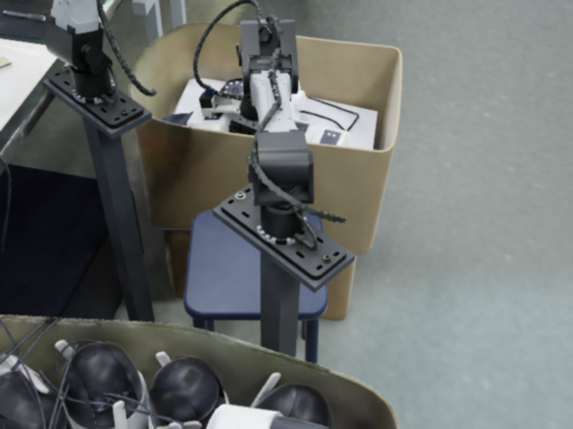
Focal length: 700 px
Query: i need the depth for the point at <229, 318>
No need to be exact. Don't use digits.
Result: one hundred thirty-four centimetres
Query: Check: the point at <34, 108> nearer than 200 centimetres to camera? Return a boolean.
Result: true
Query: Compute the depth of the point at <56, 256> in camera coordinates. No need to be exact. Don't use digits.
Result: one hundred sixty-six centimetres
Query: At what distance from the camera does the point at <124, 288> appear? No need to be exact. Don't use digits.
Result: one hundred sixty-two centimetres
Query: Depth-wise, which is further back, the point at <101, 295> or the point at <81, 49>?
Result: the point at <101, 295>
